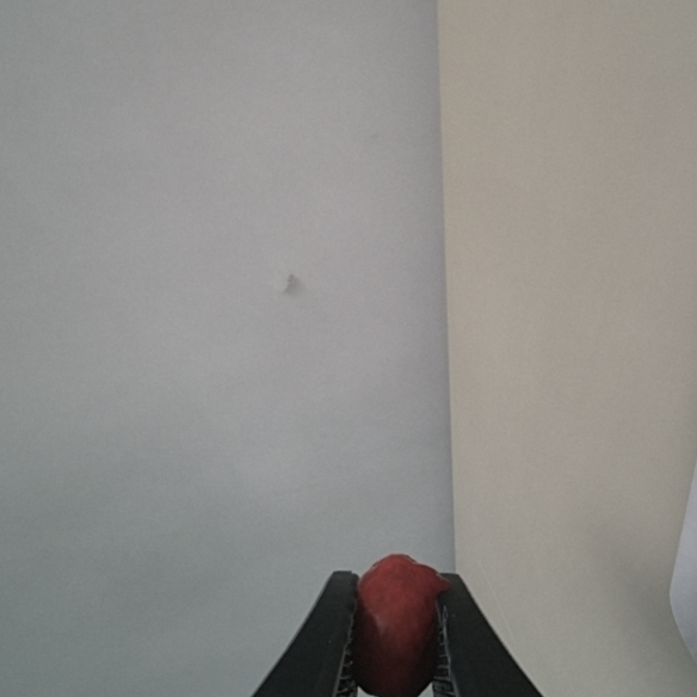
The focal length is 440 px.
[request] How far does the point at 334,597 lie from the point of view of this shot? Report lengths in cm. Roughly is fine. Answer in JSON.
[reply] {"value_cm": 9}
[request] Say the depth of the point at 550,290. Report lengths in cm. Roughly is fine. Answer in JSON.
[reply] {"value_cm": 20}
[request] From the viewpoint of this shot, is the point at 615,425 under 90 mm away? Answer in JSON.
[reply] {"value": false}
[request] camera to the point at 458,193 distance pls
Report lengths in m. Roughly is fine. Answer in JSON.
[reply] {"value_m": 0.27}
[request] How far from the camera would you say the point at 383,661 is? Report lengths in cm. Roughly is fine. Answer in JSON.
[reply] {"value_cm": 8}
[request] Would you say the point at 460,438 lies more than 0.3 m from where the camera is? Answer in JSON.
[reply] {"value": true}
